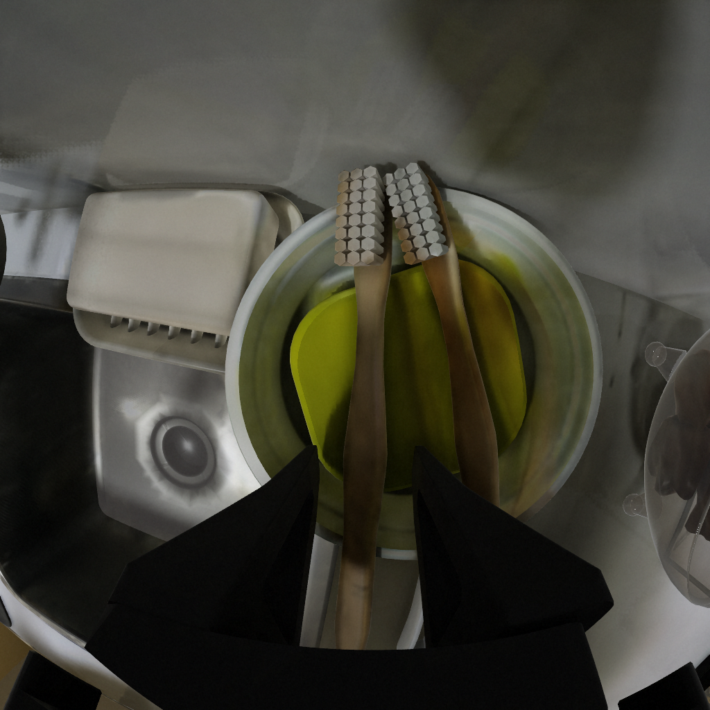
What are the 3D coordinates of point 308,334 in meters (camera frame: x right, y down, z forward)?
(-0.016, -0.007, 0.122)

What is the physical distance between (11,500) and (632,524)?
58.2cm

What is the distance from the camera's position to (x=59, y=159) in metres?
0.094

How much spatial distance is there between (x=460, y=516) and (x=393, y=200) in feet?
0.265

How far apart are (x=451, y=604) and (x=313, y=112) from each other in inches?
5.26

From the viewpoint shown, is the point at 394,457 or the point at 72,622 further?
the point at 72,622

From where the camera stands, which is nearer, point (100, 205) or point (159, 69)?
point (159, 69)

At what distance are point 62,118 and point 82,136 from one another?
1.5cm

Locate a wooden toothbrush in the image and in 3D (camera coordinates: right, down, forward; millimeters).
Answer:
(369, 439), at (4, 24, 99)

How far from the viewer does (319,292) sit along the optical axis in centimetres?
13.9

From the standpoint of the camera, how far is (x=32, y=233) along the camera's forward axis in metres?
0.168

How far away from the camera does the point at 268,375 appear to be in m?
0.130

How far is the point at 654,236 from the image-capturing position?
0.287 ft

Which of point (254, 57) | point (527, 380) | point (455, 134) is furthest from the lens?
point (527, 380)

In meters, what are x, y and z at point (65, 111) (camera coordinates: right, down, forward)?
(-0.087, -0.073, 0.061)

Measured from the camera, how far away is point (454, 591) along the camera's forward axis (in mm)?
79

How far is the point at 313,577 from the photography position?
17.4 cm

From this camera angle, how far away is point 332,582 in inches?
6.89
